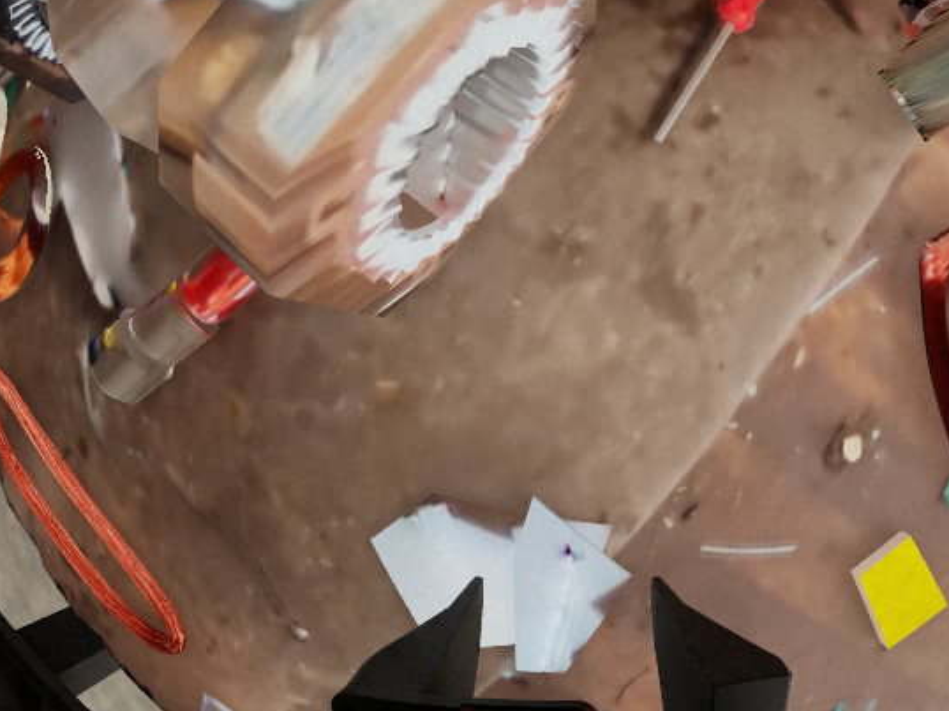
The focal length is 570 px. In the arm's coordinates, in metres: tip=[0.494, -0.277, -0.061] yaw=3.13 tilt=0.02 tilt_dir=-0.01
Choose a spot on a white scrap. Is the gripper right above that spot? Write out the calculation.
White scrap: at (560, 611)
Spot straight below the gripper: (568, 577)
Error right in the picture ≈ -0.004 m
Error up in the picture ≈ -0.016 m
Picture right, in the arm's axes = (cos(yaw), sin(yaw)) = (cos(3.13), sin(3.13)) = (-1.000, 0.012)
Picture up, in the arm's axes = (-sin(yaw), cos(yaw)) = (-0.012, -1.000)
Move = error right * picture right + error up * picture up = -0.004 * (-1.000, 0.012) + (-0.016) * (-0.012, -1.000) = (0.004, 0.016) m
Goal = tip + move = (0.494, -0.277) + (0.004, 0.016) = (0.498, -0.261) m
Distance to move = sqrt(0.004^2 + 0.016^2) = 0.016 m
Lined up (within 0.02 m)? 0.016 < 0.02, so yes
